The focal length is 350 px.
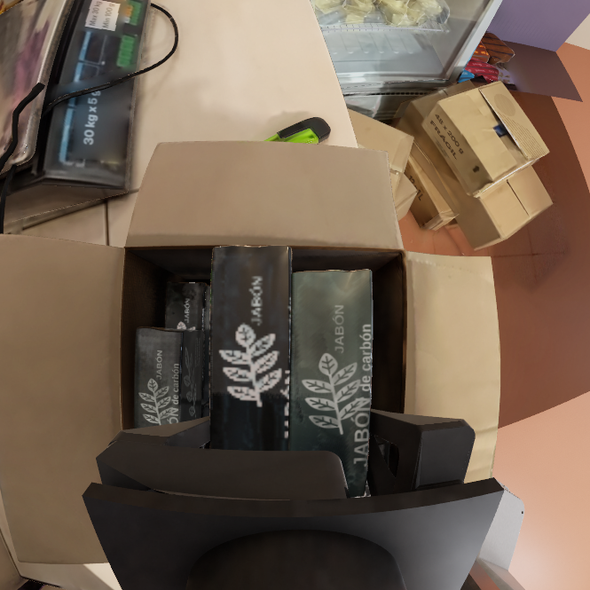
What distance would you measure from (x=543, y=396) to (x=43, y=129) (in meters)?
1.757

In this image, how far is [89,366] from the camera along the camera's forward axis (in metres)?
0.199

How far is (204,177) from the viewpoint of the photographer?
0.780ft

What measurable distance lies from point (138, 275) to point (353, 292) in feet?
0.550

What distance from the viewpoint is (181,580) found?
6.8cm

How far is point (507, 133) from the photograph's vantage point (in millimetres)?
877

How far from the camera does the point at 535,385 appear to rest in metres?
1.229

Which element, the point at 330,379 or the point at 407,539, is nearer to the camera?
the point at 407,539

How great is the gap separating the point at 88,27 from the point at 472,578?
1.157m

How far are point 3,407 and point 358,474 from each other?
0.216 m

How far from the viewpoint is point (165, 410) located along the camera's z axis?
22.2 centimetres

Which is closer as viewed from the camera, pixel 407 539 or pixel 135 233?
pixel 407 539

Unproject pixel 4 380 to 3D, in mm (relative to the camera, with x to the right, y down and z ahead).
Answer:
(-184, 53, 166)

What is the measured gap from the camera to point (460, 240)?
4.066 feet

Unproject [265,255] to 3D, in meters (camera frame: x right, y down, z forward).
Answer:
(-0.012, -0.017, 0.150)

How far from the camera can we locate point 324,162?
24.6cm

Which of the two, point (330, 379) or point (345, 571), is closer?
point (345, 571)
